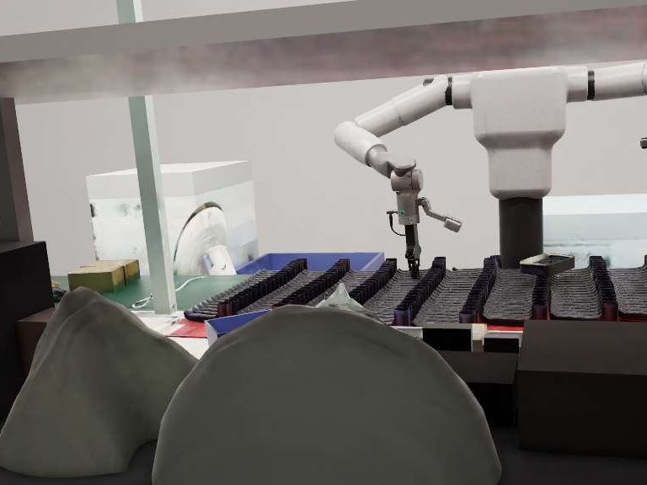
depth reading for the white box at pixel (198, 173):
2.8m
camera proximity the large grey-green bag at pixel (105, 359) vs the point at (602, 397):
the point at (602, 397)
the point at (127, 94) observed depth:
1.4m
Euclidean the point at (273, 366)–the large grey-green bag at pixel (105, 359):
0.3m
straight-line distance the point at (58, 480) to the point at (496, 171):
1.4m
the point at (320, 267) range from camera:
3.3m
the point at (141, 249) distance from viewpoint:
2.9m
distance camera to the point at (58, 480):
1.0m
